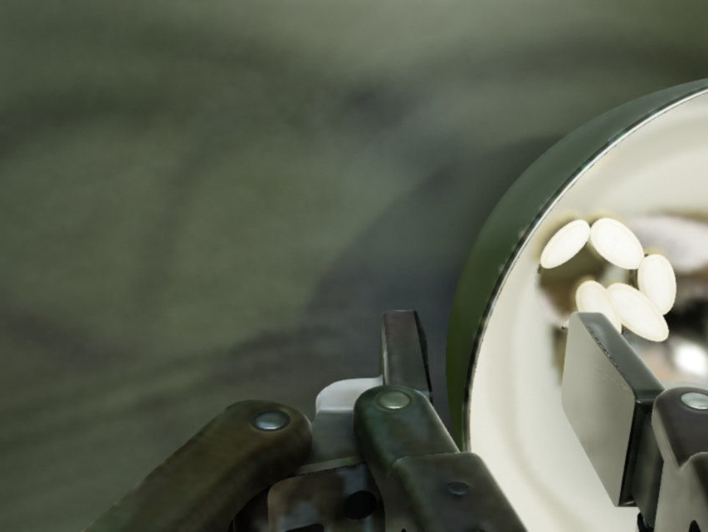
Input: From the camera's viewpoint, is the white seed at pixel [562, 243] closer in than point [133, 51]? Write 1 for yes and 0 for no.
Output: 0
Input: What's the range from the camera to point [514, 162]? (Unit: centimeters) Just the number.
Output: 21
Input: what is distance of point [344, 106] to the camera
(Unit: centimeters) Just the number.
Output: 20
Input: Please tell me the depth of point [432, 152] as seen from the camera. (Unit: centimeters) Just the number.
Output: 21
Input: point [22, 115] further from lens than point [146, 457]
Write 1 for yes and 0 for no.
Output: 0
